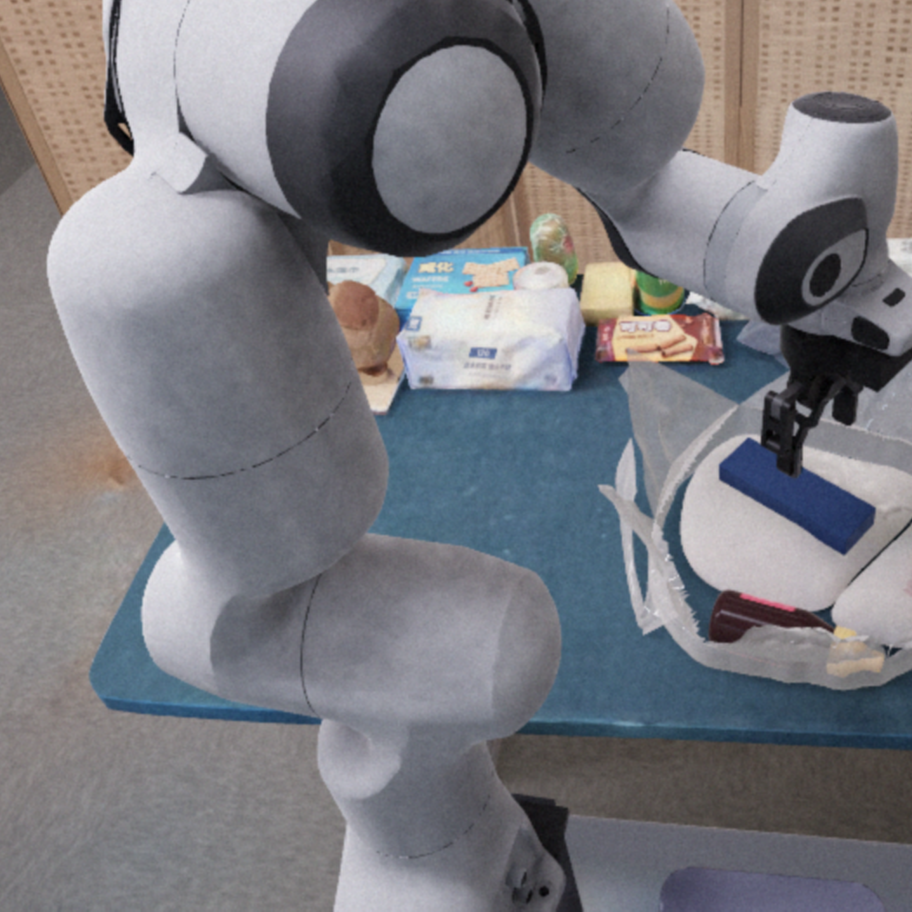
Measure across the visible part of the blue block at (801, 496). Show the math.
Actual span ≈ 15.9 cm
Edges: (729, 453), (864, 534)
Span in pixels = √((864 − 729)² + (534 − 453)²) = 157 px
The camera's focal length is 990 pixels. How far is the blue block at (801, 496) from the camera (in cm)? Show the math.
Distance from the camera = focal length × actual span / span in pixels = 990 × 15.9 / 157 = 100.3 cm
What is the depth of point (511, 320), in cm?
124.1
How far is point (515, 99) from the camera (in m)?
0.355
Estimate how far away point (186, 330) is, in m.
0.376
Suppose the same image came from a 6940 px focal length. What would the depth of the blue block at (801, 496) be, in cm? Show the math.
Distance from the camera = focal length × actual span / span in pixels = 6940 × 15.9 / 157 = 702.8 cm
